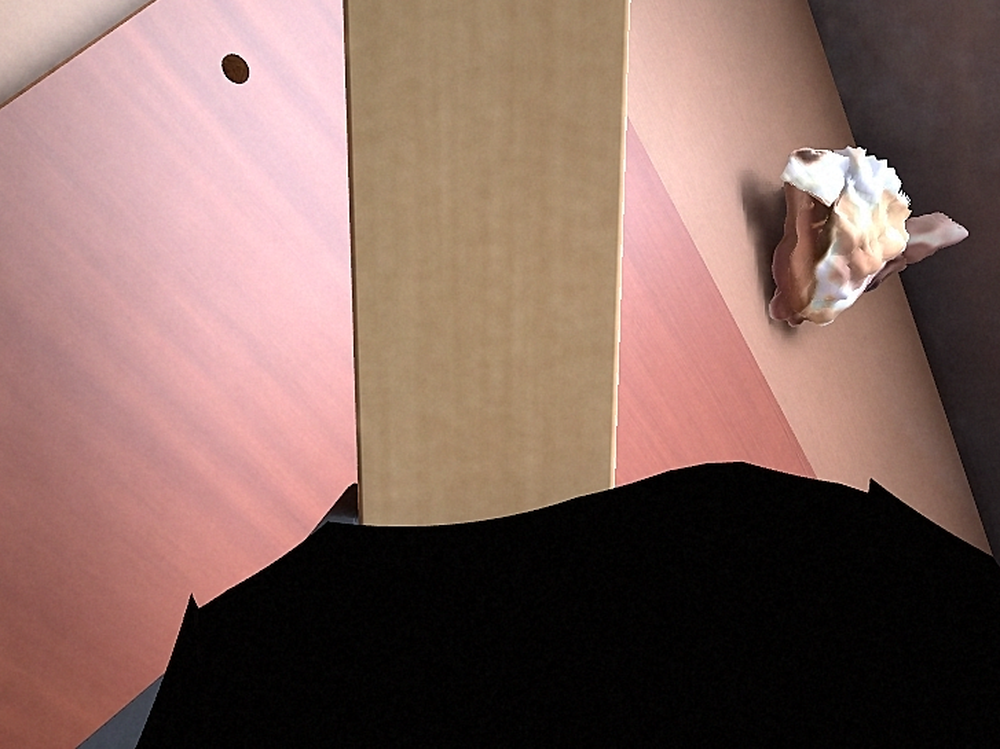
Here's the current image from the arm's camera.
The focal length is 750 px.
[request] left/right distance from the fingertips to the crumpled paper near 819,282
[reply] 19.8 cm to the right
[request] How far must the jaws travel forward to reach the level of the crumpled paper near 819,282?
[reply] 28.9 cm
